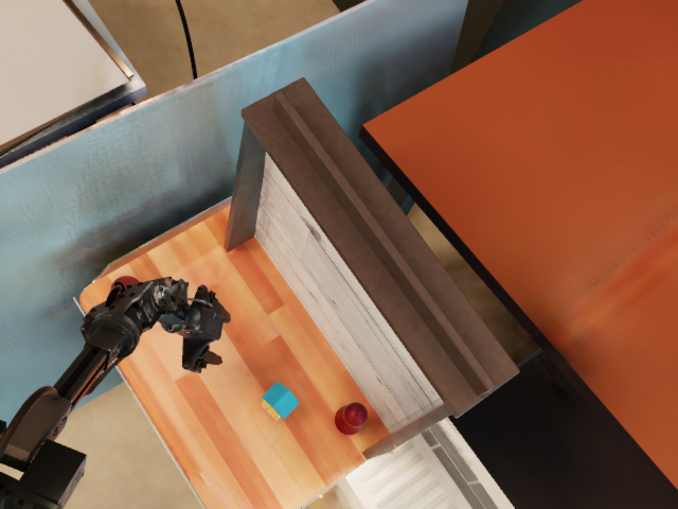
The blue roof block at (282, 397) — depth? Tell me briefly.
The estimated depth of the blue roof block at (282, 397) from the camera is 97.5 centimeters.
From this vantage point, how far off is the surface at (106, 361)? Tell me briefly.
Seen from the camera, the surface at (106, 361) lies at a depth of 73.7 centimeters.
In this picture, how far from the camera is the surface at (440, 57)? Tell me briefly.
Looking through the camera, the surface at (440, 57) is about 128.6 centimeters away.
